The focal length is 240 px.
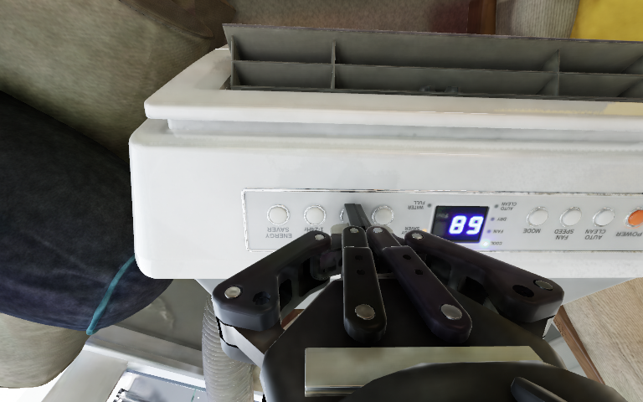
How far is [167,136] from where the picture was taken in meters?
0.160

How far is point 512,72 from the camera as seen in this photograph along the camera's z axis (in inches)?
7.97

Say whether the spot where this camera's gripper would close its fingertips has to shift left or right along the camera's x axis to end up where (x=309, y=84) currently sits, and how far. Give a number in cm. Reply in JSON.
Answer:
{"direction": "left", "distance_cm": 3.2}

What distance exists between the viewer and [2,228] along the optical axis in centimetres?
17.5

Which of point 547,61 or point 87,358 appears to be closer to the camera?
point 547,61

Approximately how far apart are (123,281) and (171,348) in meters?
0.999

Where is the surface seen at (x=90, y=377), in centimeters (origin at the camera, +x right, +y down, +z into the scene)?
(-73.5, 56.1, 77.7)

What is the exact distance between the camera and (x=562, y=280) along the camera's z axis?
0.240 meters

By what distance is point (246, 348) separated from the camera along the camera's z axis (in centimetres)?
7.9

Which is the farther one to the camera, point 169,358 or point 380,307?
point 169,358

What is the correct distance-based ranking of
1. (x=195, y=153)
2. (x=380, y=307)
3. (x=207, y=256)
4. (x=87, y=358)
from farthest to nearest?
(x=87, y=358) → (x=207, y=256) → (x=195, y=153) → (x=380, y=307)

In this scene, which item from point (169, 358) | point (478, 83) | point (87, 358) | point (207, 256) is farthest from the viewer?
point (169, 358)

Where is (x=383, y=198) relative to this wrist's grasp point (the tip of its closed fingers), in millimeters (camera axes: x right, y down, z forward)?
(22, -12, -2)

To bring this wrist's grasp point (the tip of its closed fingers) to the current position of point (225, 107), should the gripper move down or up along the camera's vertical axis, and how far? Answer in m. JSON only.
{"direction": "up", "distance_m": 0.070}

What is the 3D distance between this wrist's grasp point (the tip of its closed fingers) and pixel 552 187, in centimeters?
14.2

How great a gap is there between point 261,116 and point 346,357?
5.55 inches

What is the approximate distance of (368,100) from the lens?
0.168 meters

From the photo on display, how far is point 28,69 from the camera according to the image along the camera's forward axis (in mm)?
223

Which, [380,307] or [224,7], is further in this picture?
[224,7]

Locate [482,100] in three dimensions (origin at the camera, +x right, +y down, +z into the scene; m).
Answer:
(0.117, -0.073, 0.177)

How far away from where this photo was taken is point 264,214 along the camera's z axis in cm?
16.9

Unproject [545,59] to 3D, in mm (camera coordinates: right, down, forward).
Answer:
(195, -123, 212)

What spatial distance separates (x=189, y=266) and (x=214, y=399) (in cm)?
71.0

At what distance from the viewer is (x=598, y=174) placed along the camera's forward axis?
0.169m

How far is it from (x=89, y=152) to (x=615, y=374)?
78.4 cm

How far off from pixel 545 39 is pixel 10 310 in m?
0.484

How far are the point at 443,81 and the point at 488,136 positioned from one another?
6.7 centimetres
